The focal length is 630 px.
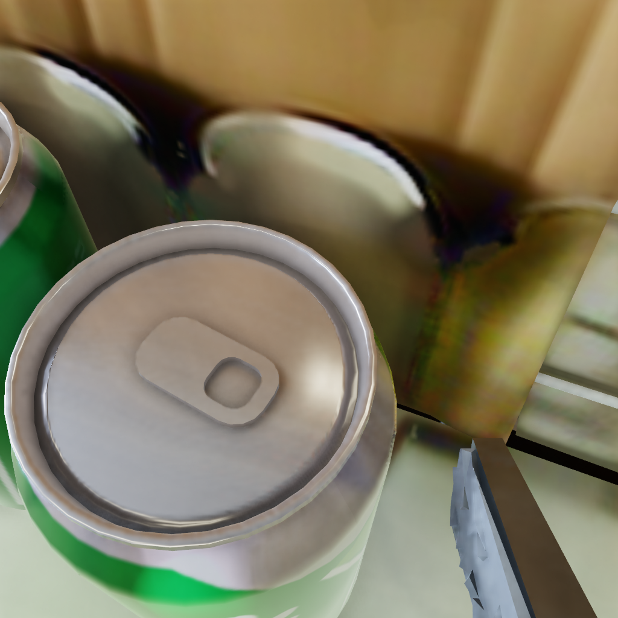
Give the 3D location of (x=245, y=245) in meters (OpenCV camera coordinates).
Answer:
(-0.011, -0.011, 0.109)

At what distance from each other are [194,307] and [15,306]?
0.041 metres

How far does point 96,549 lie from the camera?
0.275 feet

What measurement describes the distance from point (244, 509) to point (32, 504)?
31 millimetres

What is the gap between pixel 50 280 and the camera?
0.409ft

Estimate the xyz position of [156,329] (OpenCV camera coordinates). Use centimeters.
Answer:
(-2.4, 0.3, 9.7)

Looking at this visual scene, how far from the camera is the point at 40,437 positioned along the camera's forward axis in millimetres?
90

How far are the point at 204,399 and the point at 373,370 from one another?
0.025 metres

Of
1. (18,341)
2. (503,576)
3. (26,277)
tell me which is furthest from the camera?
(26,277)

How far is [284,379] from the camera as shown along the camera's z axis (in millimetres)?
94

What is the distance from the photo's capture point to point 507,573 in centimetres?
7.2

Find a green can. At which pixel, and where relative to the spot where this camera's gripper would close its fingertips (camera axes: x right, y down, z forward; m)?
(201, 478), offset (0.000, -0.004, -0.010)

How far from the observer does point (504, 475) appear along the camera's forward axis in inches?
3.38

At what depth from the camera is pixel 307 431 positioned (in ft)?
0.292

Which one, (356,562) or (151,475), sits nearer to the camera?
(151,475)

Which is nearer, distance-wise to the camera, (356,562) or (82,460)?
(82,460)

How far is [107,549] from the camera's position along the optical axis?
8.3 centimetres

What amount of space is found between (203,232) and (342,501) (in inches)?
1.97
